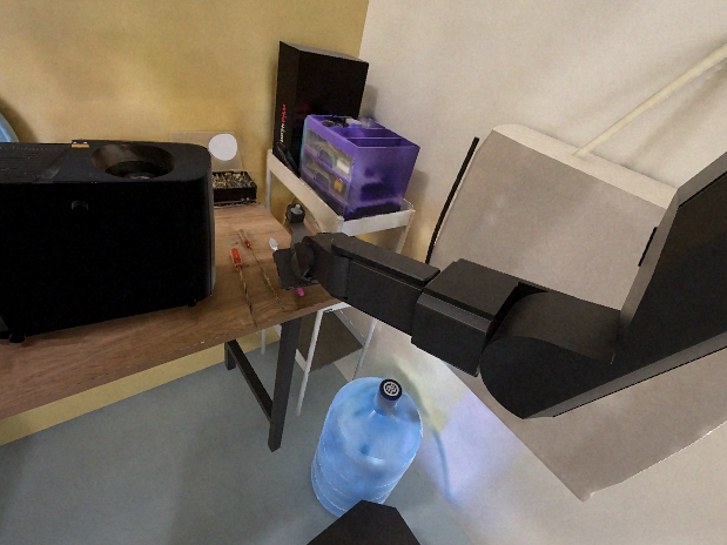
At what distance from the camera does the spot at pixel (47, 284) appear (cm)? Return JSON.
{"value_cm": 41.5}
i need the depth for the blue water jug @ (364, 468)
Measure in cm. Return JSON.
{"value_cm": 79.7}
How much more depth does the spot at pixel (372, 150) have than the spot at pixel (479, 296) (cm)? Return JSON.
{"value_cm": 32.7}
